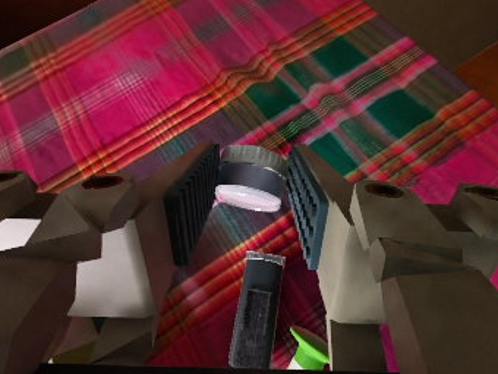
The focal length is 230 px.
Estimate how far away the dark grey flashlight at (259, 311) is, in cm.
14.7
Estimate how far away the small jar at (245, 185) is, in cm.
8.8
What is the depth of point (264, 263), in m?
0.152
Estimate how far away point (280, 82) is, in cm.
21.8
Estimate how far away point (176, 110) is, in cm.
22.1
